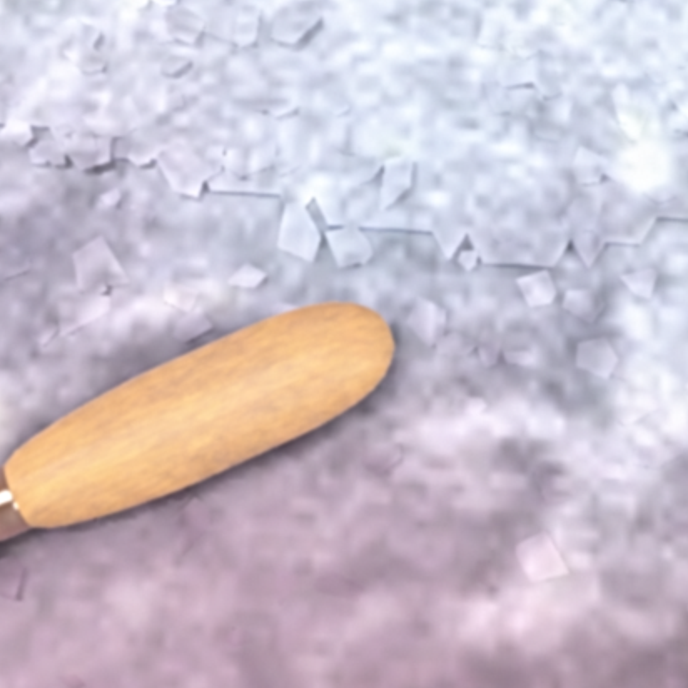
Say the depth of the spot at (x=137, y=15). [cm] 38.3 centimetres
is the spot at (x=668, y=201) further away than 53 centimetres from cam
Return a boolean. false
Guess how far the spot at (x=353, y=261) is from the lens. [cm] 36.6 centimetres
